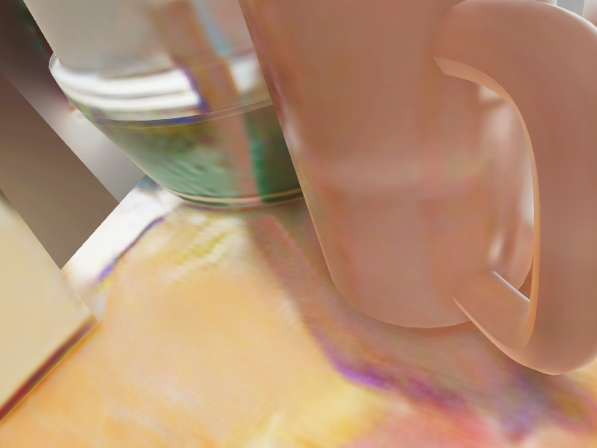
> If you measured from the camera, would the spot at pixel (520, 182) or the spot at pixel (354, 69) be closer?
the spot at pixel (354, 69)
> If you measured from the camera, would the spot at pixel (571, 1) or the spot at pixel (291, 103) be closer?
the spot at pixel (291, 103)
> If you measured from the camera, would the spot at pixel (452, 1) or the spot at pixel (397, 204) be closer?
the spot at pixel (452, 1)
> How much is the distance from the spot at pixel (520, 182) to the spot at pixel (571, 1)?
13.2 centimetres
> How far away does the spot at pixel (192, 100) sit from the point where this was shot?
15.9 centimetres
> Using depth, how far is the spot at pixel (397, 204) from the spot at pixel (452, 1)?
4.4 centimetres
